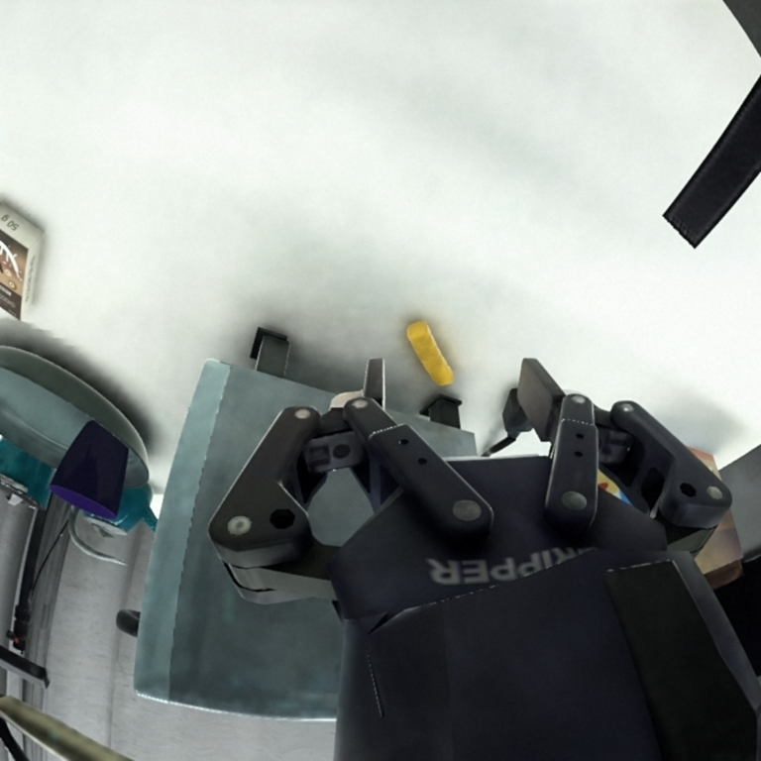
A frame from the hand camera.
### To get the tool pointing straight at the spot at [159, 245], which way do I go and by how much? No need to be exact.
6 inches left / 2 inches up

### How far should the end effector advance along its axis to be level with the toy fry? No need to be exact.
approximately 2 inches

### How far is the spot at [461, 403] from my fingertips? No need to be exact.
approximately 4 inches

### Up or down in the image to point at the spot at [464, 268]?
up

### Robot self-check: advance 3 inches in gripper direction; still short of the spot at [464, 268]? Yes or no?
no

